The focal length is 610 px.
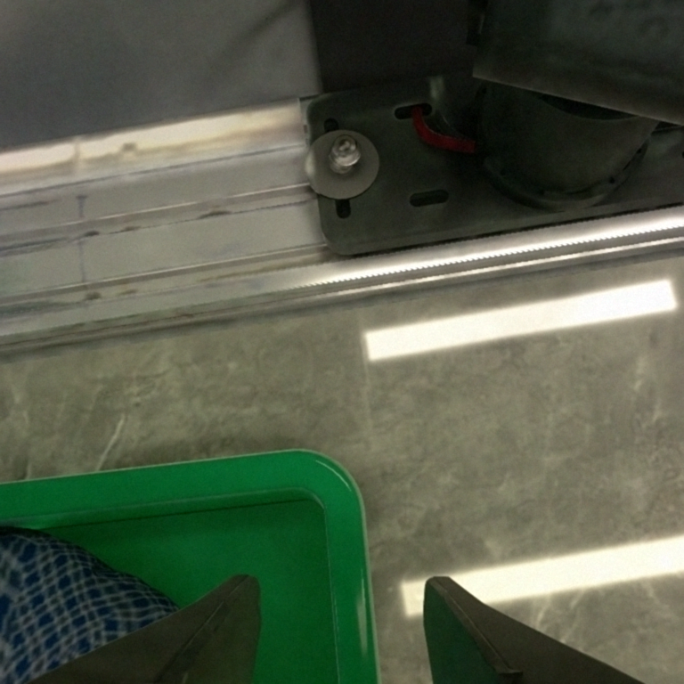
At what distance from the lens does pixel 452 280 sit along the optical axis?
282 millimetres

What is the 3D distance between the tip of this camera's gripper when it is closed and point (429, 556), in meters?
0.101

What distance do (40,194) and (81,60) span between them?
0.225ft

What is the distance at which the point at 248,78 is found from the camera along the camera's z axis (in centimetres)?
28.3

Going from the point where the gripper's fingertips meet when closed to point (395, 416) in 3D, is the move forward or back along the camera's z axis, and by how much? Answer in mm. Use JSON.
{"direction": "forward", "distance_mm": 107}

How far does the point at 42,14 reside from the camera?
0.298m

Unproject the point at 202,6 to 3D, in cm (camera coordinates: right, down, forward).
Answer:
(-6.7, -16.1, 29.3)

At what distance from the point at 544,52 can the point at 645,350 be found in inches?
5.94

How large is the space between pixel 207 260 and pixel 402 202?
0.291 ft

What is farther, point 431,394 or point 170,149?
point 170,149

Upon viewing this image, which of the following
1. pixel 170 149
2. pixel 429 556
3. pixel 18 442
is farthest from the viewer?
pixel 170 149

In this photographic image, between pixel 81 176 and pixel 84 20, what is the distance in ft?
0.269

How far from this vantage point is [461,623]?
10.8cm

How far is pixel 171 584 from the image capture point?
0.238m

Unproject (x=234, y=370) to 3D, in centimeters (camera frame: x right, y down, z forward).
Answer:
(-4.5, 1.2, 25.8)

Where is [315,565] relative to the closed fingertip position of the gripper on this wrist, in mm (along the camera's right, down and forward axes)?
(-10, 16, 93)

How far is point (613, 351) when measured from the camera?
250mm

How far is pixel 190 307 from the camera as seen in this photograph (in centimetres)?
26.6

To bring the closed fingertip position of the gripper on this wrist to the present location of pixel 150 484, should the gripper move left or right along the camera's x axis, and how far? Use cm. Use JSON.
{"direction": "left", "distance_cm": 5.9}

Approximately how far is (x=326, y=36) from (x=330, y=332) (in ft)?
0.439

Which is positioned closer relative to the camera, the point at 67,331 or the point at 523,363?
the point at 523,363

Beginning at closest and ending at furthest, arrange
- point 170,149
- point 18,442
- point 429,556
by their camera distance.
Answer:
point 429,556 → point 18,442 → point 170,149

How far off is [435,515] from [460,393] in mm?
50

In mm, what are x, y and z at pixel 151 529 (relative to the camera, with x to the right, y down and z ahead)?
(-76, 74, 243)

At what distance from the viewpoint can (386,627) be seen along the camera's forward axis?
23.3 centimetres

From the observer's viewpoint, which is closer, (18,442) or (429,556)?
(429,556)

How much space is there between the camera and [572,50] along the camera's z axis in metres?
0.137
